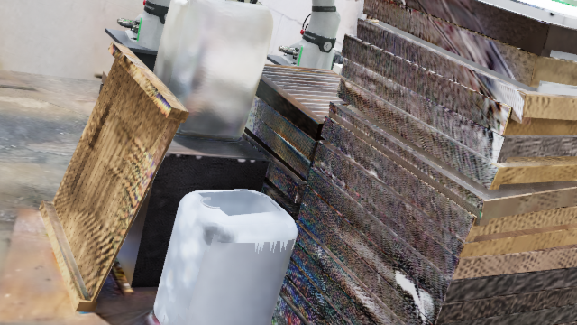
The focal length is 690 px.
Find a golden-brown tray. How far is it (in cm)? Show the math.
Location: (132, 143)
Edge pixels: (63, 277), (152, 72)
Size in pixels = √((152 − 63)² + (277 − 72)²) = 223 px
Actual size ≈ 59.7 cm
Depth = focal length × actual size / size in pixels = 690 × 59.7 / 223 = 184.7 cm
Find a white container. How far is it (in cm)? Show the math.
Location: (249, 260)
Edge pixels: (168, 248), (284, 276)
Size in pixels = √((284 − 168)² + (276 − 248)²) = 119 px
Actual size ≈ 30.2 cm
Depth = focal length × actual size / size in pixels = 690 × 30.2 / 119 = 175.1 cm
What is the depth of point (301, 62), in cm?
253.5
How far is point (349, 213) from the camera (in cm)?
164.4
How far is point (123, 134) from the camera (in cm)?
187.9
